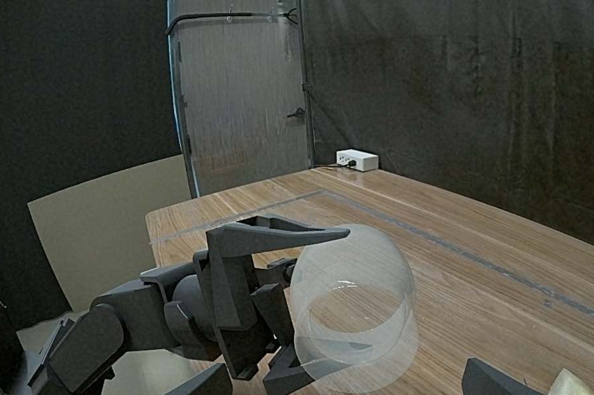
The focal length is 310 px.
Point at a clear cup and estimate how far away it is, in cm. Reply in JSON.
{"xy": [346, 343], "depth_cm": 13.2}
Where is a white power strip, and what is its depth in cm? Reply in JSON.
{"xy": [367, 159], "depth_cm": 97.4}
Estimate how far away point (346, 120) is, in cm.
106.7
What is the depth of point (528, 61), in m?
0.510
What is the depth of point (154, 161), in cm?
163.7
